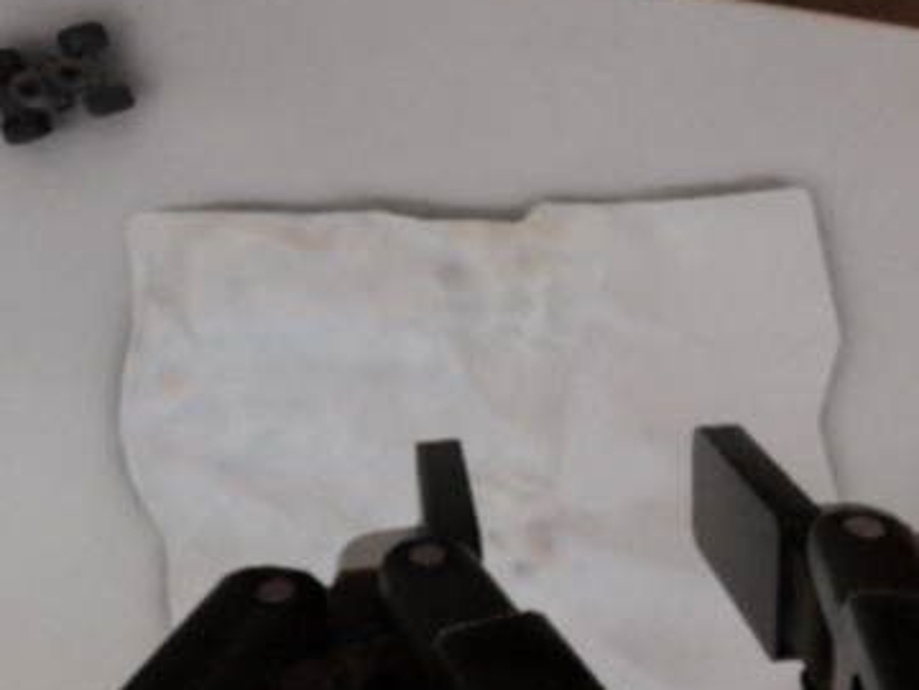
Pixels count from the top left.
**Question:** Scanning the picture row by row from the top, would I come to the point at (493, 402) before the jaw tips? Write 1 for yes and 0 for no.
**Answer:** 1

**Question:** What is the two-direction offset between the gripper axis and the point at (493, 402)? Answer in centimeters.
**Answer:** right by 0.1 centimeters, down by 3.0 centimeters

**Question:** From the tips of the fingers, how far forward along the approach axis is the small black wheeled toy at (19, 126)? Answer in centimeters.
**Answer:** 12.8 centimeters

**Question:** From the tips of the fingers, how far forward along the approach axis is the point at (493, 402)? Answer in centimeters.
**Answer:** 12.3 centimeters

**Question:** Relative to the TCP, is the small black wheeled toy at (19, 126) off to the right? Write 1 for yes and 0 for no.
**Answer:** 0

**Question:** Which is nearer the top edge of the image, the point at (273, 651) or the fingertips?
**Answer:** the fingertips

